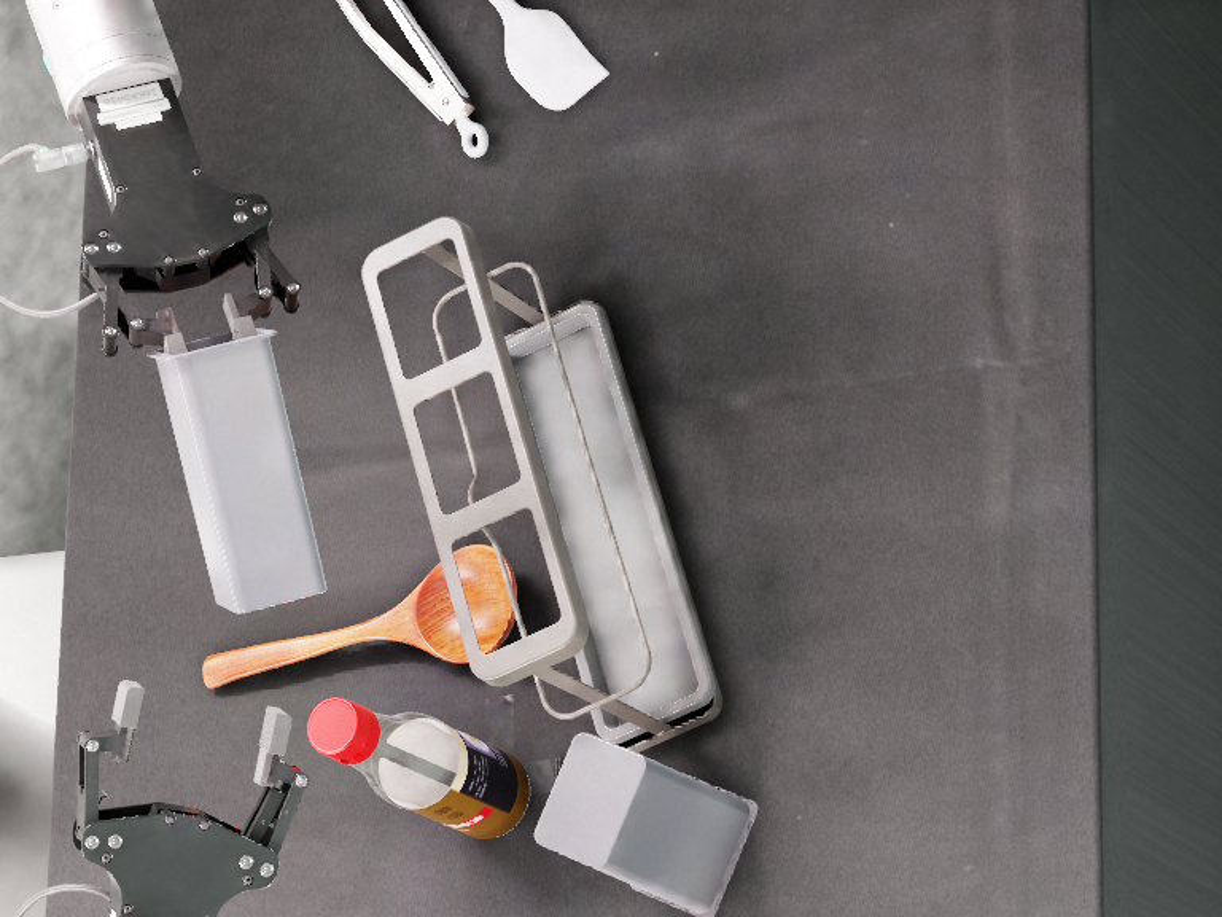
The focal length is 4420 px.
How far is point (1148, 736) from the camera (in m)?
2.194
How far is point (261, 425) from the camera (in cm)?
197.0
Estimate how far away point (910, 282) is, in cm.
224.0
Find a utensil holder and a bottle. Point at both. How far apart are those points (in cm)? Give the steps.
Utensil holder: at (503, 664), depth ≈ 210.0 cm
Bottle: at (439, 787), depth ≈ 217.6 cm
Offset in the image plane ≈ 7.2 cm
Depth offset = 217.6 - 210.0 = 7.6 cm
Total distance = √(offset in the image plane² + depth offset²) = √(7.2² + 7.6²) = 10.5 cm
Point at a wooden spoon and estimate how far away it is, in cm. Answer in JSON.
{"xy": [428, 605], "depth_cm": 230.3}
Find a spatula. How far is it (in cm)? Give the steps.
Pixel: (541, 70)
Edge pixels: (510, 70), (566, 23)
Apparent size = √((566 - 510)² + (70 - 23)²) = 73 px
Physical size ≈ 3.9 cm
Distance = focal length × physical size / apparent size = 4420 × 3.9 / 73 = 236.1 cm
